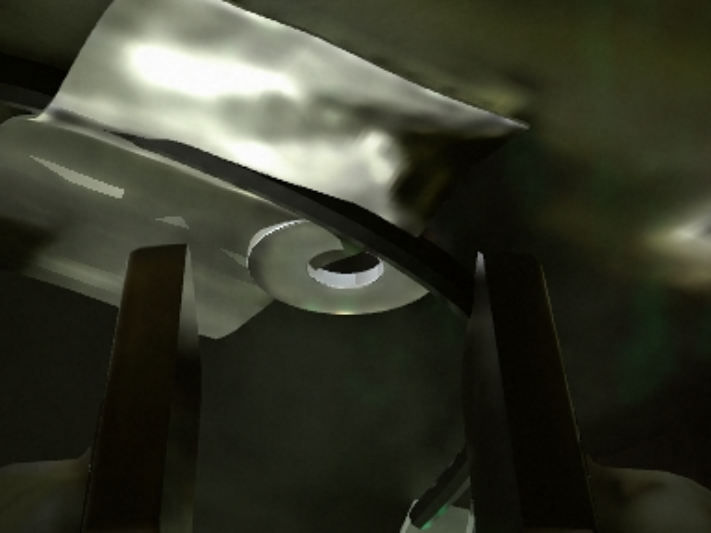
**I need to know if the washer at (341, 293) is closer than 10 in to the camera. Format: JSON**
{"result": true}

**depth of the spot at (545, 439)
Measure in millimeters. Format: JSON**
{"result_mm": 97}

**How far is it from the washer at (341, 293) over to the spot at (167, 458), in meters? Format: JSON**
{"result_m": 0.041}

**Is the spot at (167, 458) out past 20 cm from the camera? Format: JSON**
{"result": false}

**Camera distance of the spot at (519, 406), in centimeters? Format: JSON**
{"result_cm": 10.0}

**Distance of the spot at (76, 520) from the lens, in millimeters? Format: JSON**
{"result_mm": 92}

